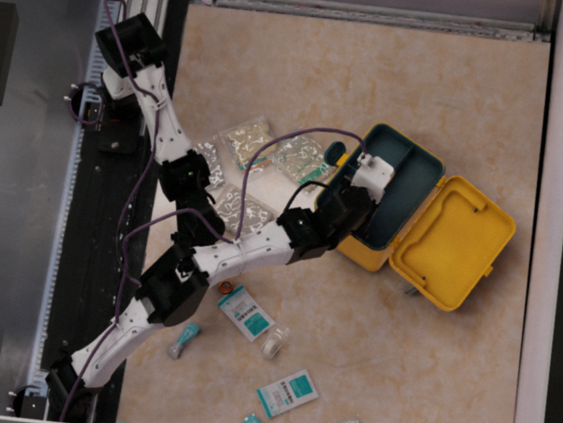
> Distance of the small teal packet seen at (252, 419) from the lens (meters)? Use a full sentence.
In this image, the depth of the small teal packet seen at (252, 419) is roughly 4.21 m.
> Distance of pixel (208, 307) from the lens (meters)? Use a full sentence.
In this image, the depth of pixel (208, 307) is roughly 4.31 m.
> Distance of the yellow medicine kit box seen at (433, 254) from the lens (meters)? Use a full sentence.
In this image, the depth of the yellow medicine kit box seen at (433, 254) is roughly 4.27 m.
> Distance of pixel (533, 345) from the lens (meters)? Use a full sentence.
In this image, the depth of pixel (533, 345) is roughly 3.82 m.
> Distance of pixel (256, 320) from the lens (meters)? Use a full sentence.
In this image, the depth of pixel (256, 320) is roughly 4.30 m.
> Distance of pixel (436, 285) from the lens (meters)? Use a full sentence.
In this image, the depth of pixel (436, 285) is roughly 4.25 m.
> Find the depth of pixel (463, 279). I need it in meters. Answer in a sentence.
The distance between the camera and pixel (463, 279) comes out to 4.27 m.
> Estimate depth: pixel (207, 287). I need it in meters. Tell me briefly.
Along the camera's viewing axis, pixel (207, 287) is 3.92 m out.
